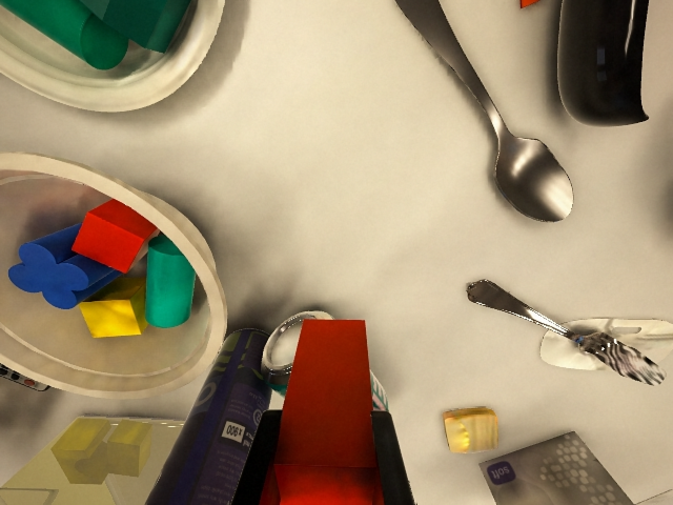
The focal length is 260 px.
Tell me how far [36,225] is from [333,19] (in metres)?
0.216

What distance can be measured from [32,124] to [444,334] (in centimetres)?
32.8

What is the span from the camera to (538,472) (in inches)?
11.50

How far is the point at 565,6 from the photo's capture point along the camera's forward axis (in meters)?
0.130

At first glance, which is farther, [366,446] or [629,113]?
[629,113]

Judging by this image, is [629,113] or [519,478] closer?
[629,113]

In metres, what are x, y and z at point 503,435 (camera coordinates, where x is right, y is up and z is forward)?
(0.193, -0.212, 0.304)

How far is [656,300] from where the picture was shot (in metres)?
0.227

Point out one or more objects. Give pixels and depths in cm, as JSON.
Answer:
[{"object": "flat off-white slab", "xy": [649, 339], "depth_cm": 24.4}, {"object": "metal spoon", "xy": [518, 162], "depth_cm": 17.3}, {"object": "red block", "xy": [324, 362], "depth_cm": 10.0}, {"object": "blue clover-shaped block", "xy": [81, 273], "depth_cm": 14.7}]

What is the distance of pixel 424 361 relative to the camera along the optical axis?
25.1 centimetres

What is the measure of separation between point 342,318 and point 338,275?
43mm

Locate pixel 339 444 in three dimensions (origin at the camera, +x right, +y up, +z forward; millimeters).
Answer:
(1, -54, 74)

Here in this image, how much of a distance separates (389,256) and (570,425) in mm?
315

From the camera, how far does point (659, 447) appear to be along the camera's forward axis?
324mm

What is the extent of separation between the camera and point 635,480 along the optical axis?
14.03 inches

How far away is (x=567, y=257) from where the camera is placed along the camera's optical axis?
0.207m

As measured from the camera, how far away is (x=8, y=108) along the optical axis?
0.154 metres

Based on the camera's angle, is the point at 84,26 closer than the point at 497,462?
Yes
